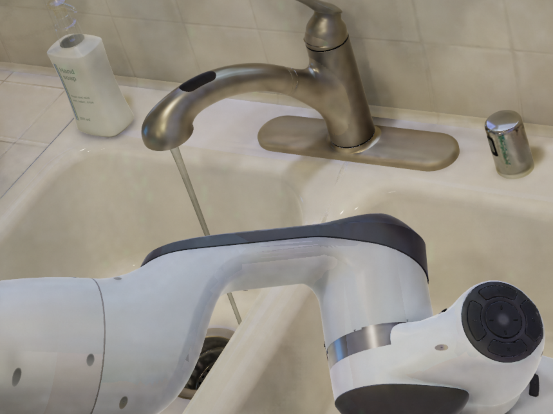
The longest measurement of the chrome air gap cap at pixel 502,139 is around 0.08 m.
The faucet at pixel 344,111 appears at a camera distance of 1.46 m.
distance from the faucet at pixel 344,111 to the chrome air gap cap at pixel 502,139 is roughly 0.19 m
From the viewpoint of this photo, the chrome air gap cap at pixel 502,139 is 1.38 m away.
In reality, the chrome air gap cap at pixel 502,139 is 0.04 m wide.
